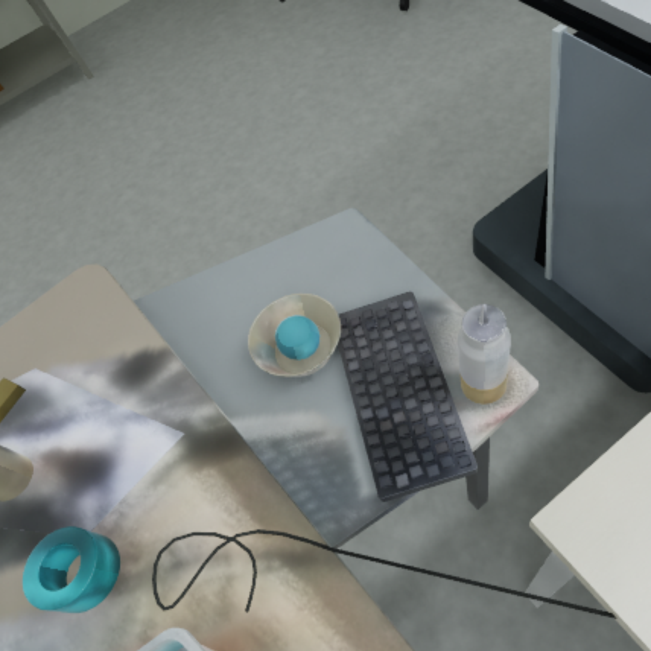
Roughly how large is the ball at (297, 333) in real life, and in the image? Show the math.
Real span ≈ 6.4 cm
Edge pixels: (297, 315), (297, 360)
Span in the image = 360 - 315 = 45 px
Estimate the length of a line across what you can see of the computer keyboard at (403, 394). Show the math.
Real span ≈ 12.7 cm
Edge pixels: (355, 410), (445, 381)
Span in the image = √((445 - 355)² + (410 - 381)²) = 95 px
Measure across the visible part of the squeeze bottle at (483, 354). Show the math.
Real span ≈ 5.9 cm
Edge pixels: (458, 354), (509, 354)
Span in the image = 509 - 458 = 51 px
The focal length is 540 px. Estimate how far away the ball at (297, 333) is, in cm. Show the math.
Depth = focal length · real span / span in the image = 540 · 6.4 / 45 = 76.8 cm
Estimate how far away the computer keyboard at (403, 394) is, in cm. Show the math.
Depth = focal length · real span / span in the image = 540 · 12.7 / 95 = 72.2 cm
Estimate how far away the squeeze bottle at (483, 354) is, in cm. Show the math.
Depth = focal length · real span / span in the image = 540 · 5.9 / 51 = 62.5 cm
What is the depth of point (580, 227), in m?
1.196
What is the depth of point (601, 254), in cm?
119.7
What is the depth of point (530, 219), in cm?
153.2
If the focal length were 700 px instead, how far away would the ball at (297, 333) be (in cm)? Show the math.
Depth = focal length · real span / span in the image = 700 · 6.4 / 45 = 99.6 cm
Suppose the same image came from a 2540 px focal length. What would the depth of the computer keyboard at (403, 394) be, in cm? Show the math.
Depth = focal length · real span / span in the image = 2540 · 12.7 / 95 = 339.6 cm
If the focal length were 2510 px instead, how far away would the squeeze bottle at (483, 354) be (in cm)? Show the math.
Depth = focal length · real span / span in the image = 2510 · 5.9 / 51 = 290.4 cm
